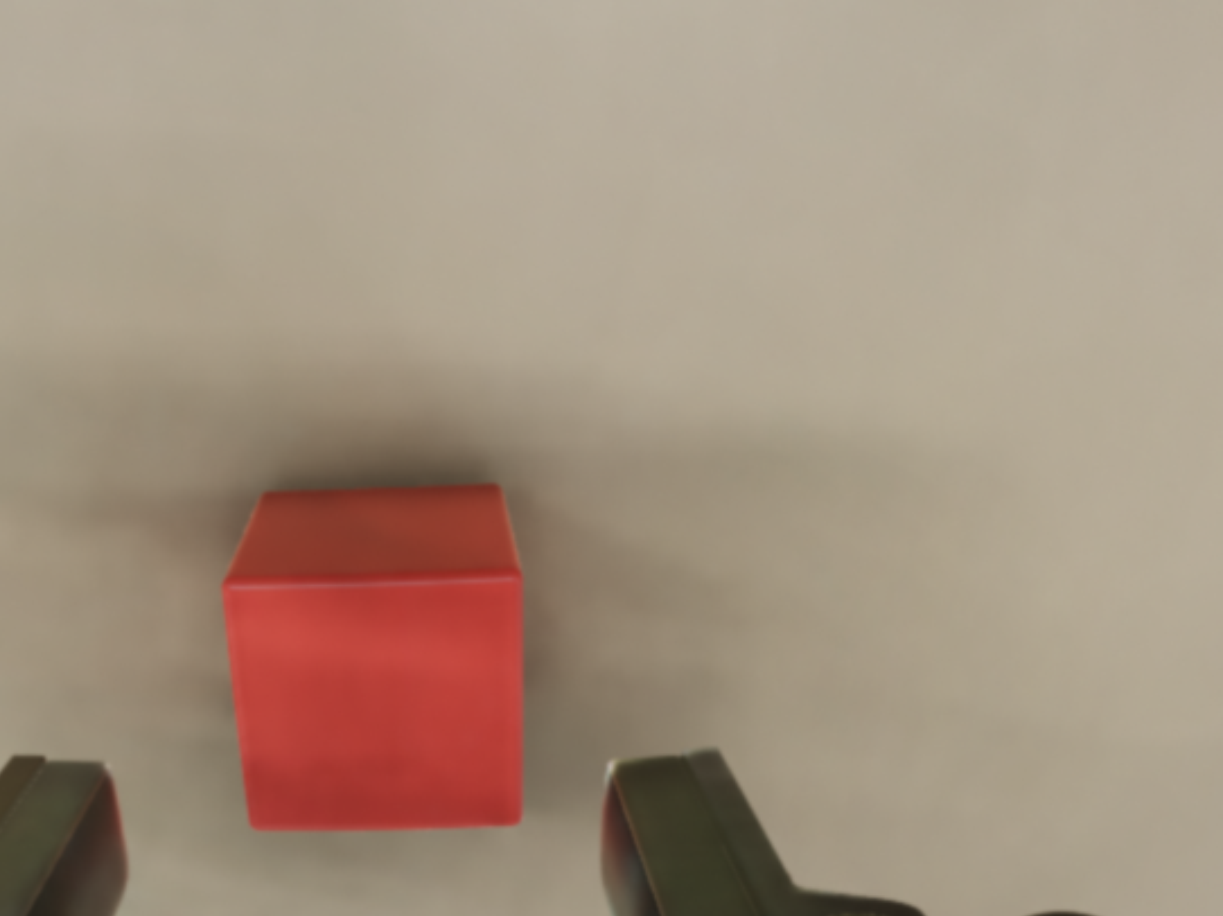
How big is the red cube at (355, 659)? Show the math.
Physical size: about 4.8 cm
Edge pixels: (230, 664), (523, 654)
Apparent size = sqrt((523 - 230)^2 + (664 - 654)^2) = 293 px
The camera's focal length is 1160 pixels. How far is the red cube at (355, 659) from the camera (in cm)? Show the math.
Depth = focal length * physical size / apparent size = 1160 * 4.8 / 293 = 19.0 cm
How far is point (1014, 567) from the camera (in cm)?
23.7
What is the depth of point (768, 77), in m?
0.217
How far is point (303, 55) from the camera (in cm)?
21.5
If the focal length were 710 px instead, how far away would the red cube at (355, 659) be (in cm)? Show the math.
Depth = focal length * physical size / apparent size = 710 * 4.8 / 293 = 11.6 cm
